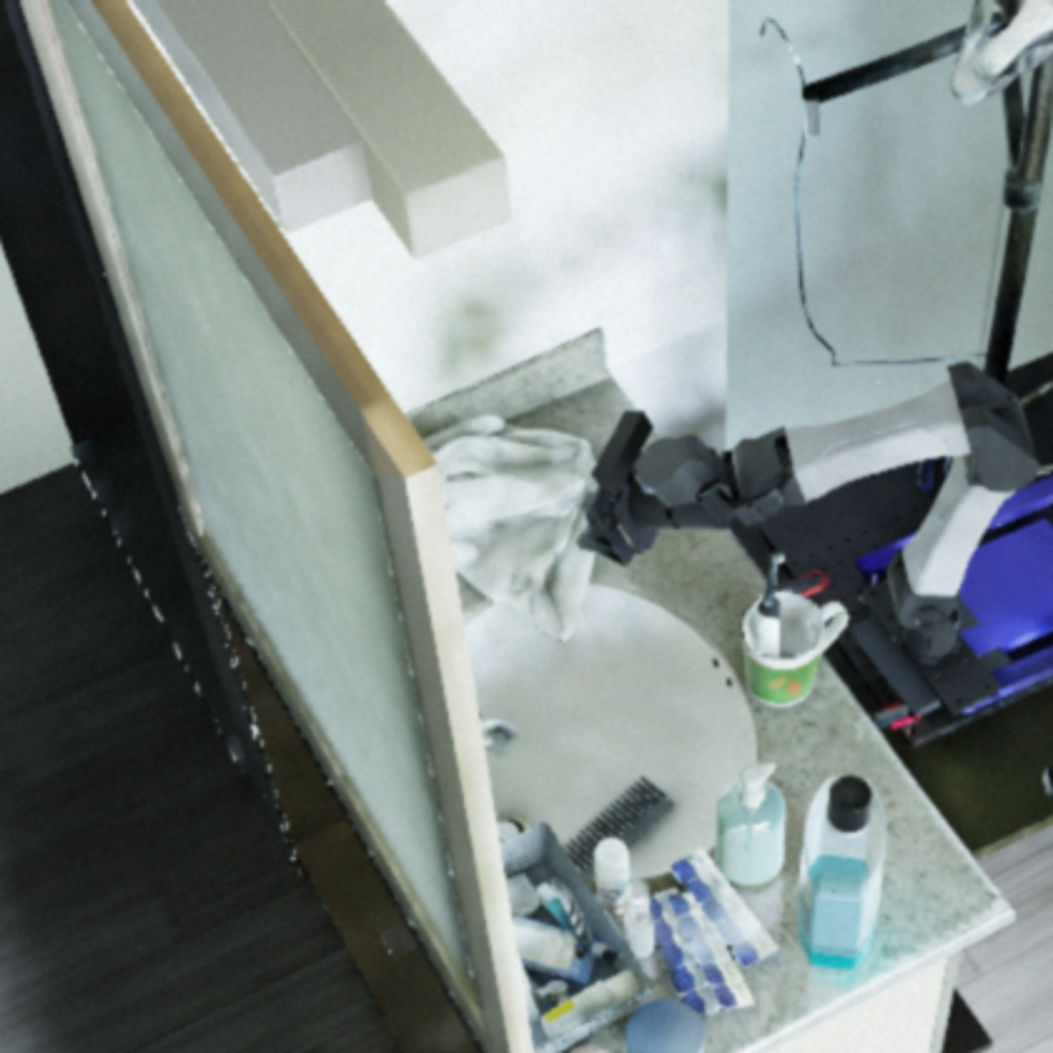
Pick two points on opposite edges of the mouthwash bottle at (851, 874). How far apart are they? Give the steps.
Real size ≈ 8.1 cm
Opposite edges: (800, 869), (882, 878)
Size in the image = √((882 - 800)² + (878 - 869)²) = 82 px
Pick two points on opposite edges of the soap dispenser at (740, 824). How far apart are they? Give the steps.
Real size ≈ 6.9 cm
Opposite edges: (717, 824), (784, 824)
Size in the image = 784 - 717 = 67 px
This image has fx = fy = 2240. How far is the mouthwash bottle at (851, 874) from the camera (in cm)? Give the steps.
Depth = focal length · real size / size in the image = 2240 · 8.1 / 82 = 221.3 cm
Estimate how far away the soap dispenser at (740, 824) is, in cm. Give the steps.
Depth = focal length · real size / size in the image = 2240 · 6.9 / 67 = 230.7 cm
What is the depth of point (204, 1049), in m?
3.223
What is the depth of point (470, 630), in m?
2.662
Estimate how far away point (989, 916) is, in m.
2.371
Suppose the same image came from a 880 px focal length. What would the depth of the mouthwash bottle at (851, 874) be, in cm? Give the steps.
Depth = focal length · real size / size in the image = 880 · 8.1 / 82 = 86.9 cm
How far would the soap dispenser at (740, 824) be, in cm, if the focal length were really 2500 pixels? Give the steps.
Depth = focal length · real size / size in the image = 2500 · 6.9 / 67 = 257.5 cm
